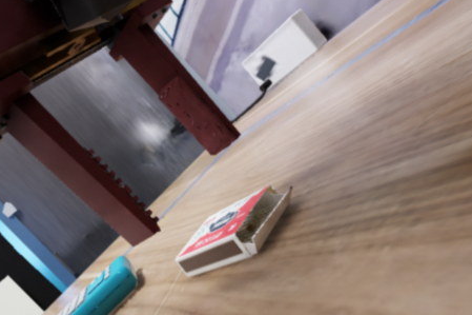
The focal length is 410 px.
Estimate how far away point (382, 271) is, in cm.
10.4
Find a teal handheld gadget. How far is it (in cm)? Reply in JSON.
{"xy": [89, 298], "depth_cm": 27.8}
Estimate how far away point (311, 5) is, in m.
0.703
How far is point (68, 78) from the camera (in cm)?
200.4
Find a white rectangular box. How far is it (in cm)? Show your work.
Pixel: (278, 61)
Opposite edges: (252, 77), (314, 24)
Size in pixels = √((314 - 252)² + (77 - 24)²) = 82 px
Physical size ≈ 14.3 cm
Distance from the camera = focal length · physical size / size in pixels = 410 · 14.3 / 82 = 71.5 cm
